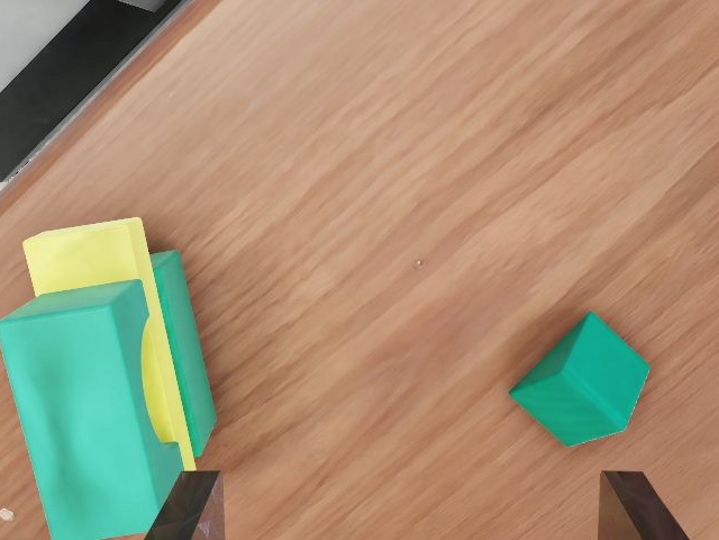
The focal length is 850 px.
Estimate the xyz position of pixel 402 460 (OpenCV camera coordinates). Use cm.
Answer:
(1.5, 6.6, 29.3)

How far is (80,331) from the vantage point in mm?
206

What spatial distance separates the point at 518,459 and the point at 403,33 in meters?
0.15

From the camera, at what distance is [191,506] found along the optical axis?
137 mm

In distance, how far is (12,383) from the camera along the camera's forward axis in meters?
0.21

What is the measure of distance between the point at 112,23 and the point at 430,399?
2.612 feet

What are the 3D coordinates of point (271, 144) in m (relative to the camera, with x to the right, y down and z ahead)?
(-0.028, -0.040, 0.270)

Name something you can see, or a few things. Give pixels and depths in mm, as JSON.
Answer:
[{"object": "green arch block", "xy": [103, 477], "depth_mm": 214}, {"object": "green rectangular block", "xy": [198, 411], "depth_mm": 266}]

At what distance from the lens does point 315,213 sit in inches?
10.82

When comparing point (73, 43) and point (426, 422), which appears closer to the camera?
point (426, 422)

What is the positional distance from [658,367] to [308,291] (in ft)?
0.40

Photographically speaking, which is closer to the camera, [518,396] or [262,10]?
[262,10]

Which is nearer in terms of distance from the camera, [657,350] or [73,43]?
[657,350]

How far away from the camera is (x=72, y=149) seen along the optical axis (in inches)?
10.69

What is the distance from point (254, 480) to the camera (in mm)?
295

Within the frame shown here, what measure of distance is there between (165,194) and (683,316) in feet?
0.57

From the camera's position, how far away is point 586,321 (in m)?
0.28

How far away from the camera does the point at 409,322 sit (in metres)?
0.28
